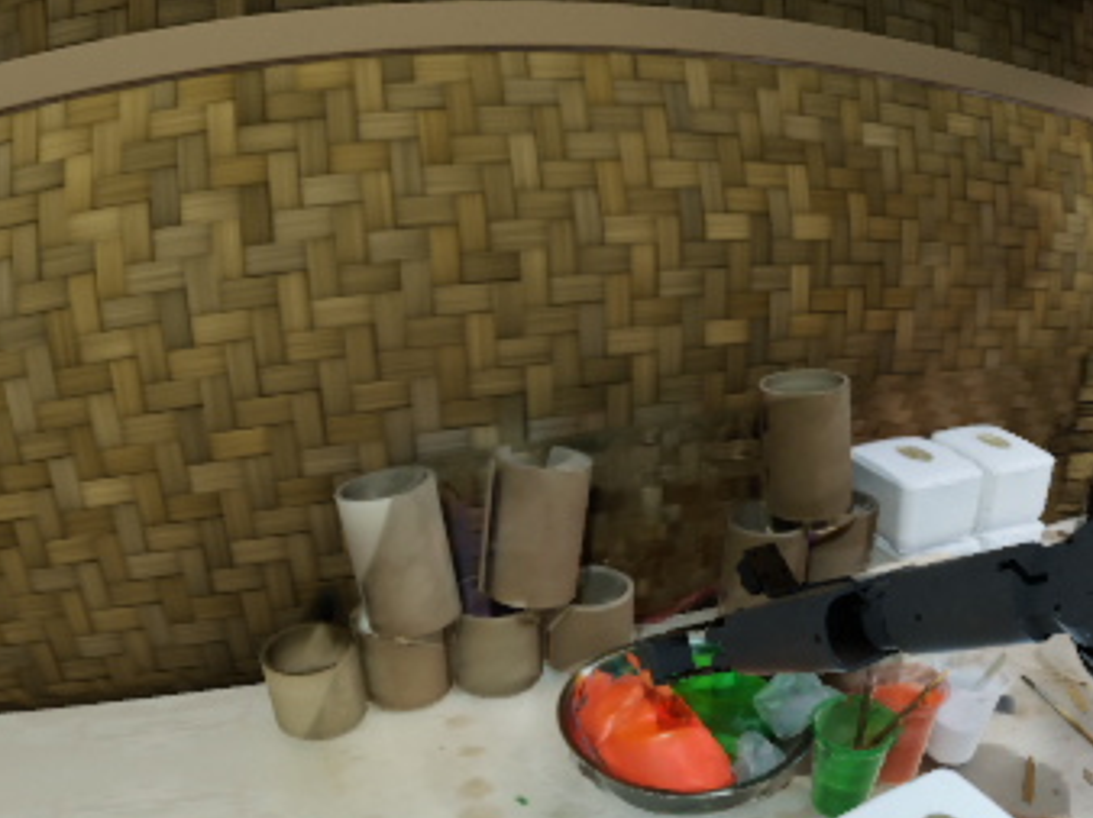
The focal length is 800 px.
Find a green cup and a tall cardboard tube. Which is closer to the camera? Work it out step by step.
Green cup: pixel (842, 771), depth ~ 55.3 cm
Tall cardboard tube: pixel (386, 577), depth ~ 68.1 cm
Compare the depths: 55.3 < 68.1
Answer: green cup
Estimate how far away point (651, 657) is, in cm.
50.5
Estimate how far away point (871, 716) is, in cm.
58.8
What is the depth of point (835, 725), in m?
0.602
